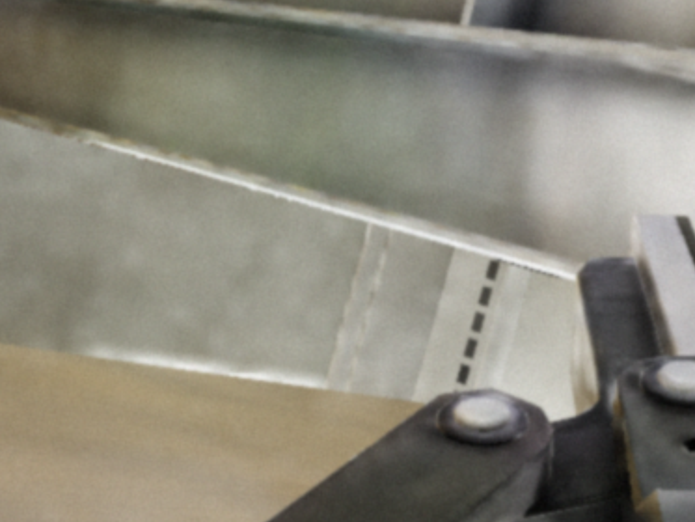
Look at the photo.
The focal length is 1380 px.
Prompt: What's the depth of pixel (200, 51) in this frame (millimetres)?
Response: approx. 390 mm

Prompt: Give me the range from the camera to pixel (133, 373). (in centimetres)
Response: approx. 101.0 cm

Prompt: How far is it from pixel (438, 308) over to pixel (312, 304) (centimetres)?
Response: approx. 15.2 cm

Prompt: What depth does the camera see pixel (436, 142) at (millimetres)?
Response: approx. 308 mm

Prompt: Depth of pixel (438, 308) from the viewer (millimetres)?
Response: approx. 1305 mm

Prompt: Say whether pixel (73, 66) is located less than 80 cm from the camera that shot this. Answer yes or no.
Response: yes

